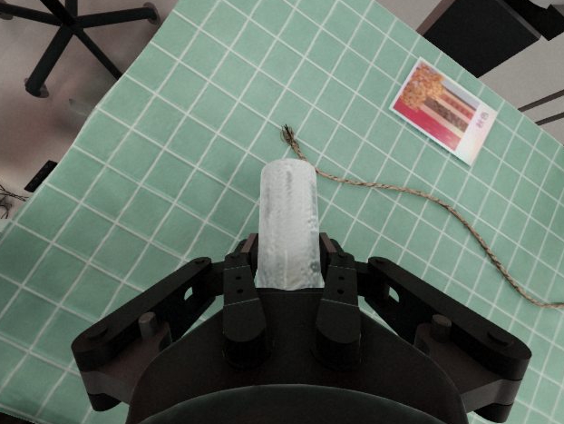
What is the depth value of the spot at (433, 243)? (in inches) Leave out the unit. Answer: 10.1
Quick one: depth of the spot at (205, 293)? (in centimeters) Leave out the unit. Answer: 10.3
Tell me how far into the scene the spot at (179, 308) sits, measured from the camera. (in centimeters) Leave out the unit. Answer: 8.4
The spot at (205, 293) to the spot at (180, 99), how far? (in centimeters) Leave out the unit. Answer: 21.7
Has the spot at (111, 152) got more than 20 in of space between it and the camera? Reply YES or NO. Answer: NO
